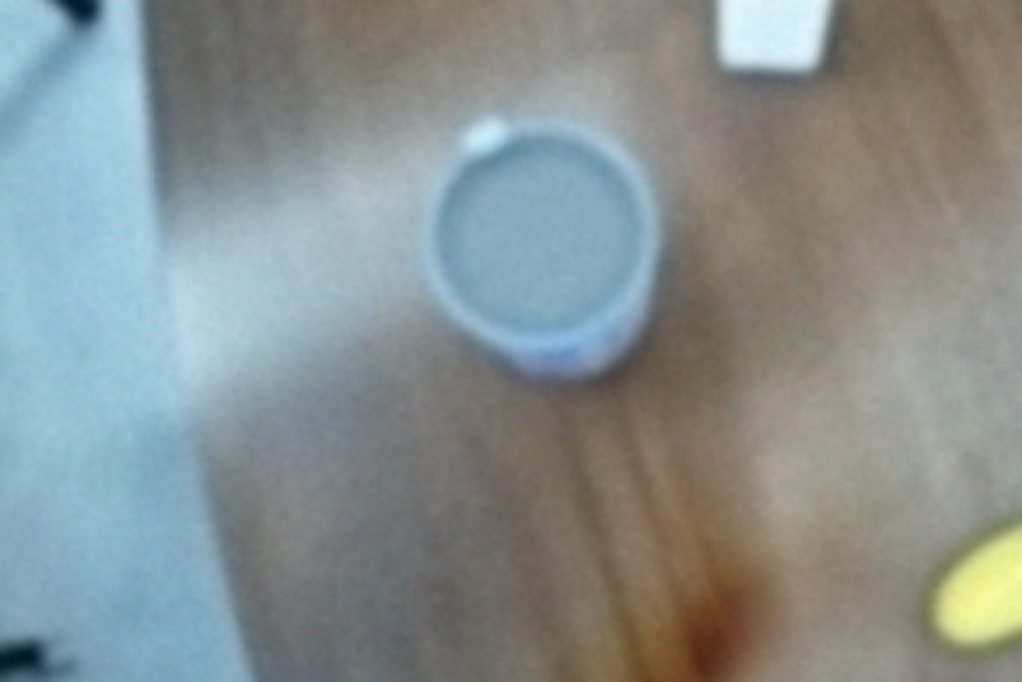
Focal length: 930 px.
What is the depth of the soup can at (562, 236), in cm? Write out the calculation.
Real size ≈ 6.7 cm
Edges: (427, 236), (653, 236)
Apparent size = 653 - 427 = 226 px
Depth = focal length · real size / apparent size = 930 · 6.7 / 226 = 27.6 cm
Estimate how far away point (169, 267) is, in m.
0.356
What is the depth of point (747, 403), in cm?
34.2
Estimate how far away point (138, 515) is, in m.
1.050
